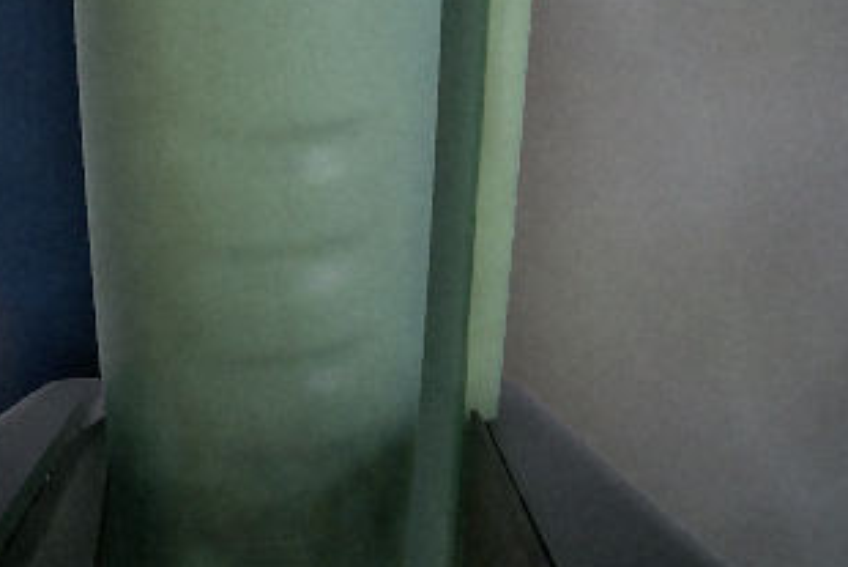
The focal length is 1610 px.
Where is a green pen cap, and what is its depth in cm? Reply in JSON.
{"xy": [373, 64], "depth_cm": 5.6}
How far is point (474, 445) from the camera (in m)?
0.067
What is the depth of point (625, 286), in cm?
7.9
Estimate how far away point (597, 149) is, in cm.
7.5
